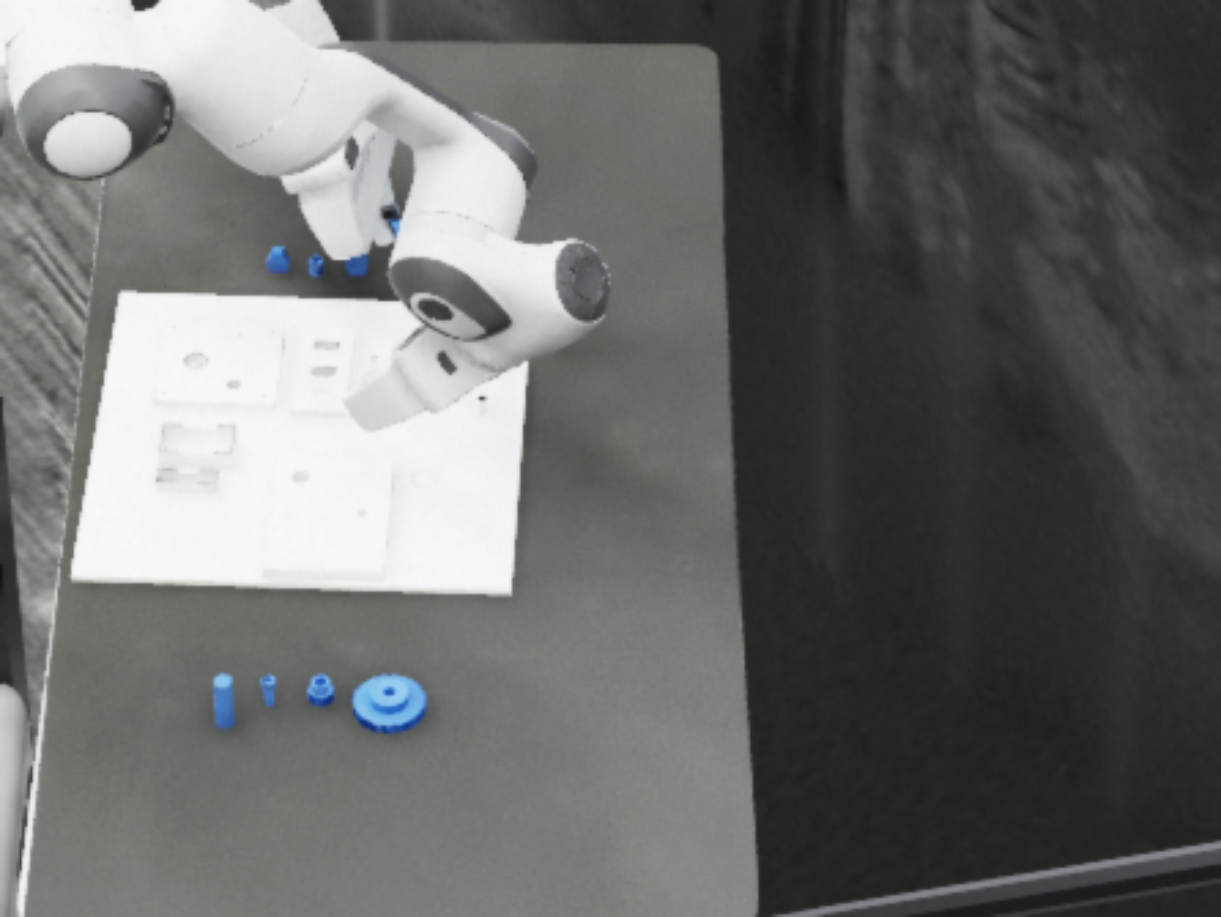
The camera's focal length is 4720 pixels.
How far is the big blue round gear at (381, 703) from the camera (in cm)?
400.9
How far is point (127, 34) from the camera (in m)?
3.713
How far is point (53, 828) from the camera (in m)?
3.907
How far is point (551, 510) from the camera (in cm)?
423.1
